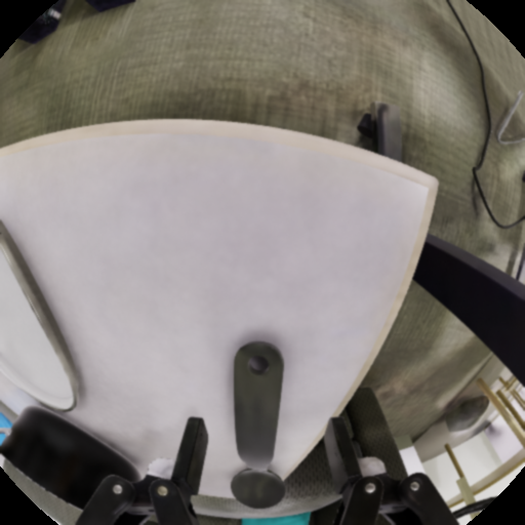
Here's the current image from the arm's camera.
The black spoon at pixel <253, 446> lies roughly 0.04 m from the fingertips.
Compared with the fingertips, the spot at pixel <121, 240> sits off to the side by 0.07 m to the left.
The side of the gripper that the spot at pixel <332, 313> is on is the right.
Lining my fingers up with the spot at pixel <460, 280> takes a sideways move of 0.29 m to the right.
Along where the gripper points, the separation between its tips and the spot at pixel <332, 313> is 0.02 m.
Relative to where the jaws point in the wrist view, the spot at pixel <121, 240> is 0.09 m up.
